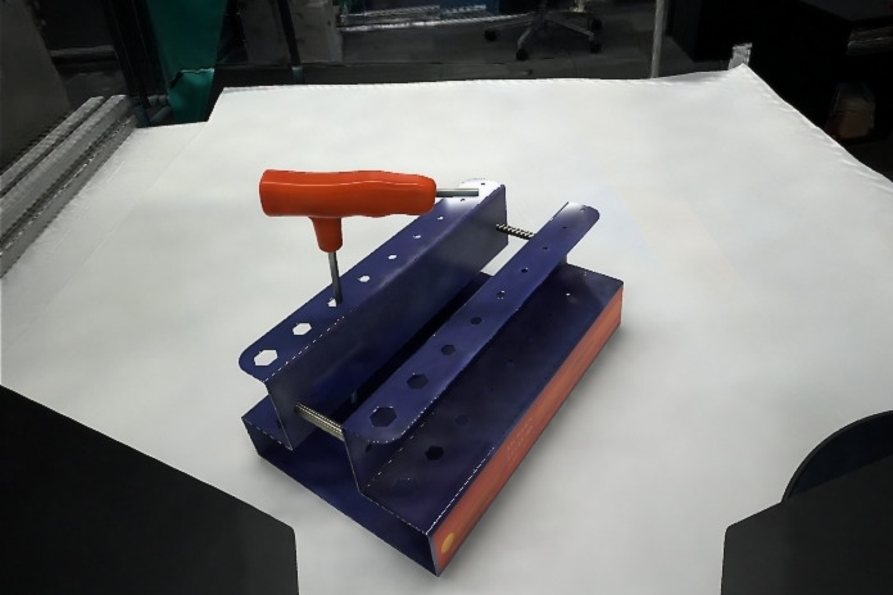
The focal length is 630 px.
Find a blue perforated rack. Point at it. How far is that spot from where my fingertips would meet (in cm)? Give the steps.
Where the fingertips would meet: at (510, 566), depth ≈ 7.3 cm
Blue perforated rack: at (470, 412), depth ≈ 30.8 cm
Ahead = object depth − fingertip depth = 30.8 − 7.3 = 23.5 cm
Right of the fingertips ≈ -1.3 cm
Down from the fingertips ≈ 4.5 cm
Distance = √(ahead² + right² + down²) = √(23.5² + (-1.3)² + 4.5²) = 24.0 cm
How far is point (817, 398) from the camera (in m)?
0.346
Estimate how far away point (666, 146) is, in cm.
59.2
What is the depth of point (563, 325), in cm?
35.3
